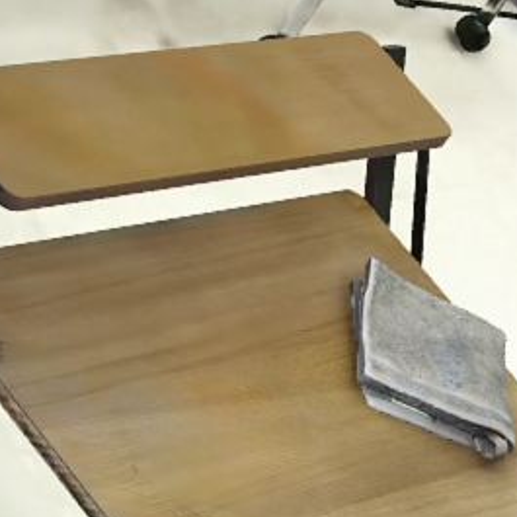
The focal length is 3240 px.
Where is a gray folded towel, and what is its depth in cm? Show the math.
Position in the image: (443, 367)
Endpoints: (353, 322), (510, 409)
Apparent size = √((510 - 353)² + (409 - 322)²) = 179 px
Real size ≈ 17.1 cm
Distance from the camera = focal length × real size / apparent size = 3240 × 17.1 / 179 = 309.5 cm
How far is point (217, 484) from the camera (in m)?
2.77
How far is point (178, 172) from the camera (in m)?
2.82
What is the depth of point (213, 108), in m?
2.93
